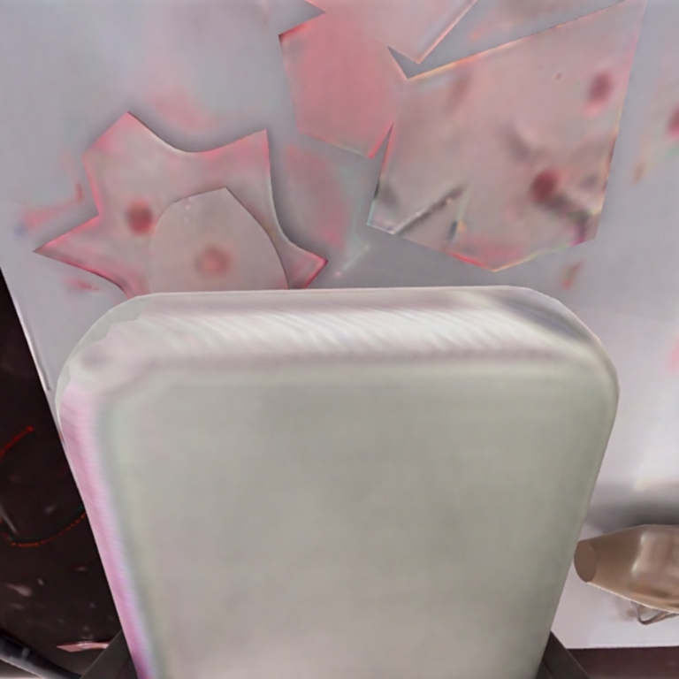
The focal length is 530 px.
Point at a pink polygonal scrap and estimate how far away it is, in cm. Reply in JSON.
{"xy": [363, 102], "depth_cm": 11.7}
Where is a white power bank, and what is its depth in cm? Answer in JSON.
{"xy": [274, 542], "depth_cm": 7.3}
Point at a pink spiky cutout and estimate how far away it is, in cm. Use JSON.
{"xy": [236, 235], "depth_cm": 13.0}
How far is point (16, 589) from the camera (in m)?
0.19
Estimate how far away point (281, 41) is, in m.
0.11
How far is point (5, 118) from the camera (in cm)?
12.0
